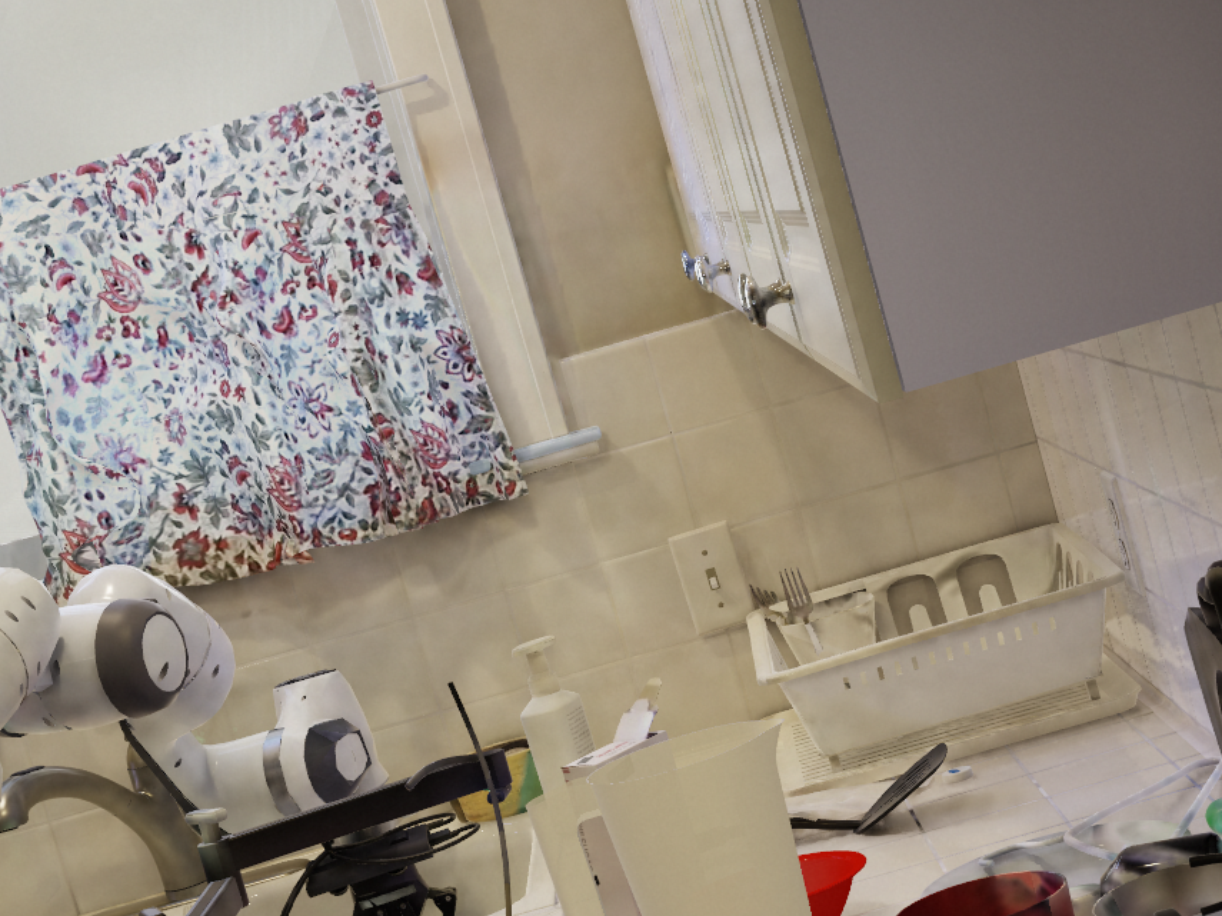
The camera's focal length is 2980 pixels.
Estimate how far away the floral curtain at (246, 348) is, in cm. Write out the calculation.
Actual span ≈ 49.7 cm
Edges: (4, 420), (447, 290)
Span in the image = √((447 − 4)² + (420 − 290)²) = 462 px
Distance from the camera = focal length × actual span / span in the image = 2980 × 49.7 / 462 = 320.6 cm
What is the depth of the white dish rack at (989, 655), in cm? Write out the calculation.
Actual span ≈ 31.7 cm
Edges: (783, 693), (1104, 603)
Span in the image = √((1104 − 783)² + (693 − 603)²) = 333 px
Distance from the camera = focal length × actual span / span in the image = 2980 × 31.7 / 333 = 283.7 cm
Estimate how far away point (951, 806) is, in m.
2.666
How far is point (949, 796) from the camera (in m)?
2.709
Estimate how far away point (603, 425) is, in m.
3.237
